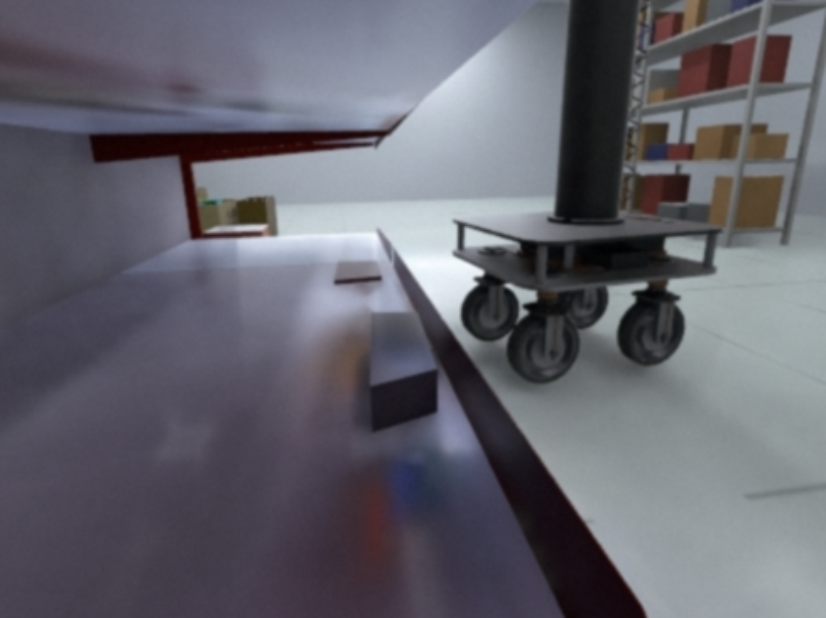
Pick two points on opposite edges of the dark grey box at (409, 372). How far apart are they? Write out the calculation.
True span ≈ 6.1 cm
Edge pixels: (369, 372), (437, 372)
Apparent span = 437 − 369 = 68 px
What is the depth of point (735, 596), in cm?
55.6
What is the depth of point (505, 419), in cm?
30.5
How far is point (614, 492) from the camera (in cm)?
73.6
